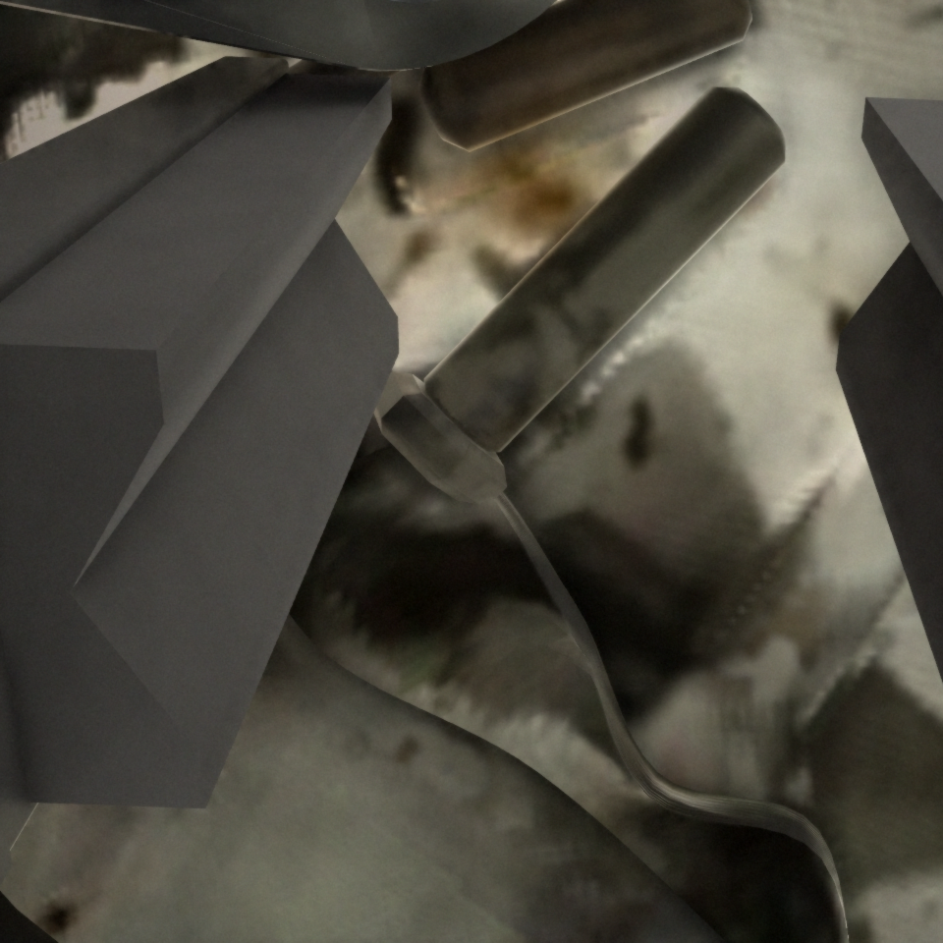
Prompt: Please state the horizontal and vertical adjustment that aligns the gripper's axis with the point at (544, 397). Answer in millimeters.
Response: left by 7 mm, then down by 18 mm

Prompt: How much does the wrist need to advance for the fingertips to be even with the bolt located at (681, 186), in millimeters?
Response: 16 mm

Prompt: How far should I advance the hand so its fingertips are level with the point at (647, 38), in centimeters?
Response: 2.2 cm

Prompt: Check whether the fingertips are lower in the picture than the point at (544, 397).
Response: no

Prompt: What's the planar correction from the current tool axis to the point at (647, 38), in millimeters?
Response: right by 2 mm, then up by 11 mm

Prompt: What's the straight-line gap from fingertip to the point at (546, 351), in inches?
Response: 0.7 in

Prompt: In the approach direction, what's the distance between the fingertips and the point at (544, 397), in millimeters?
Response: 11 mm

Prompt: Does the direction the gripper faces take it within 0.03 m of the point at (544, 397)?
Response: yes

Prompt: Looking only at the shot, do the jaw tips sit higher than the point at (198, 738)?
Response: yes

